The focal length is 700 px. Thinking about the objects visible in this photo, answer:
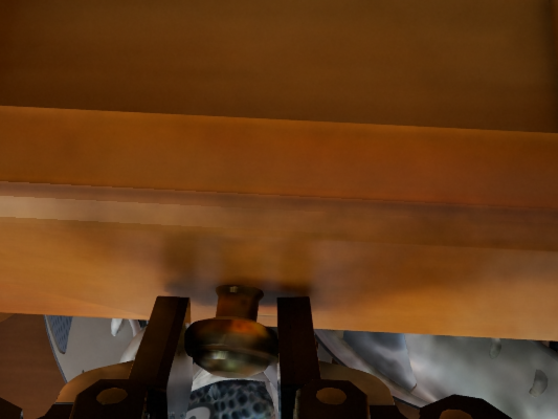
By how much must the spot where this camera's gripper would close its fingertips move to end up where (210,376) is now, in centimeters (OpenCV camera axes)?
(-1.2, 2.6, 7.3)

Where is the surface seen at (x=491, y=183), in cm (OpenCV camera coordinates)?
(3.5, -0.4, 11.6)

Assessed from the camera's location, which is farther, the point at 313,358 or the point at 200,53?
the point at 200,53

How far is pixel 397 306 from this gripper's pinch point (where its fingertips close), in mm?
37

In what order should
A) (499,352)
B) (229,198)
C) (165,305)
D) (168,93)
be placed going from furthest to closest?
1. (499,352)
2. (168,93)
3. (165,305)
4. (229,198)

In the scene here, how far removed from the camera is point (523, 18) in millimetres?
215

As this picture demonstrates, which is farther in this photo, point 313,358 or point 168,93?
point 168,93

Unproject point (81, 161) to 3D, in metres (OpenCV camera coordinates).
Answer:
(-0.033, -0.008, 0.115)

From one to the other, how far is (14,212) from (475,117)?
0.443 feet

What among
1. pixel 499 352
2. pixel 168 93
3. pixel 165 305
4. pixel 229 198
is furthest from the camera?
pixel 499 352

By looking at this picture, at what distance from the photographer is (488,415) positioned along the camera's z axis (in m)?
0.107

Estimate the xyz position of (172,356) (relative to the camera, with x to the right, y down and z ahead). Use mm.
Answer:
(-19, 27, 128)

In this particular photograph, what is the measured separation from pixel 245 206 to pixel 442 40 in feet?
0.400

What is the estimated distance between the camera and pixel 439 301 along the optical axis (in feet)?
0.503

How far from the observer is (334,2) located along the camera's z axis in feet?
0.707

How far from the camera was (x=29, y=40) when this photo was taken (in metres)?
0.207

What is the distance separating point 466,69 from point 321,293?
94 millimetres

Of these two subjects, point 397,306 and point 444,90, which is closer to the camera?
point 397,306

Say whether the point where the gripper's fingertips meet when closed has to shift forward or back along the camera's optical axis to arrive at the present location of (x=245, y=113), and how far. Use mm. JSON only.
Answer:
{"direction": "forward", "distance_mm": 43}

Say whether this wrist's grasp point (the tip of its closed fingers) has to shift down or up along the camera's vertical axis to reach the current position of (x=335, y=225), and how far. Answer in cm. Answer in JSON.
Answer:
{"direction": "up", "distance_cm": 2.6}

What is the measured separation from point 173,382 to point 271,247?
1.20 inches

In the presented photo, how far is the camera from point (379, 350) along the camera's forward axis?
289 mm

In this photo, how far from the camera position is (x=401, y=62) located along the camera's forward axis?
0.208 m

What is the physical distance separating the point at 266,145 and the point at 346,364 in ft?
0.724

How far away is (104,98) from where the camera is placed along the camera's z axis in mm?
201

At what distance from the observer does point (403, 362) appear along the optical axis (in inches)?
11.19
